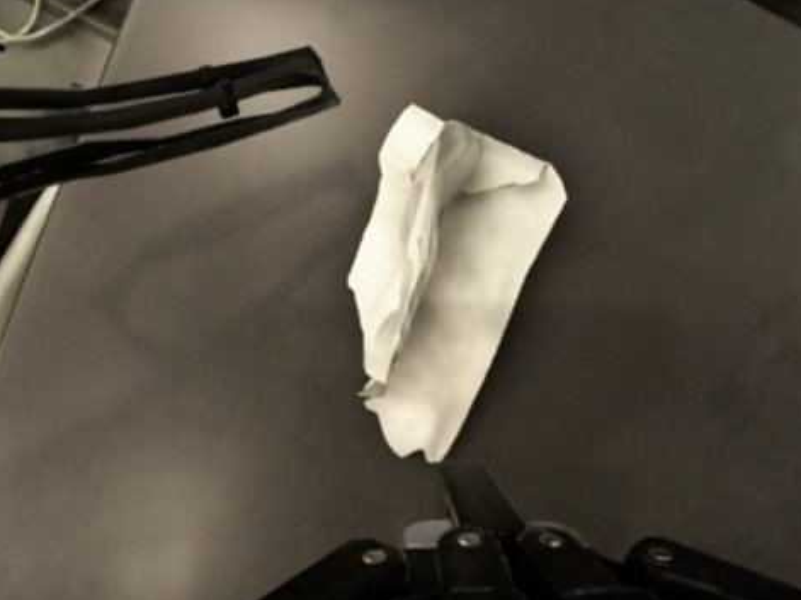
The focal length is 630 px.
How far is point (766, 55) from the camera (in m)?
0.23
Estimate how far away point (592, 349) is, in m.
0.25
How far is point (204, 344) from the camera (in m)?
0.25
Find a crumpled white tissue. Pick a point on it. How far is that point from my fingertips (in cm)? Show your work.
Where the fingertips would meet: at (461, 500), depth: about 16.3 cm
Crumpled white tissue: at (424, 325), depth: about 23.3 cm
Forward = object depth - fingertip depth = 23.3 - 16.3 = 7.0 cm
Right of the fingertips: about -0.1 cm
Down from the fingertips: about -4.7 cm
Distance = sqrt(forward^2 + right^2 + down^2) = sqrt(7.0^2 + (-0.1)^2 + (-4.7)^2) = 8.4 cm
